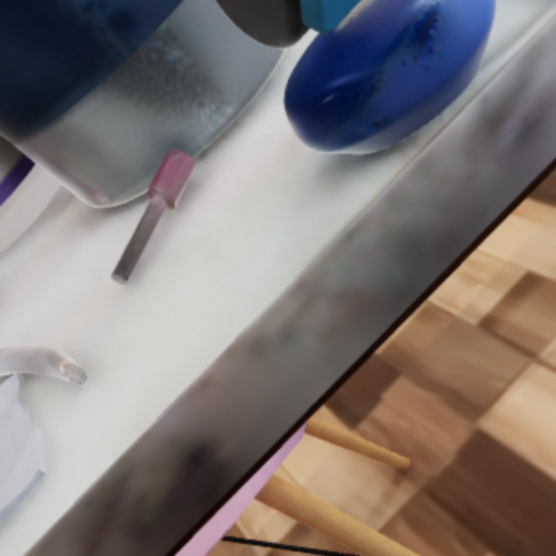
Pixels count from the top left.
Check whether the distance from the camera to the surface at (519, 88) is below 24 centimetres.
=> Yes
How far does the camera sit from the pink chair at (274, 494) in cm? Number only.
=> 75.2
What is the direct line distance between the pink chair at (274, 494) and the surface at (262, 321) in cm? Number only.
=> 64.5
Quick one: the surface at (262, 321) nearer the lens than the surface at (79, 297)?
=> Yes
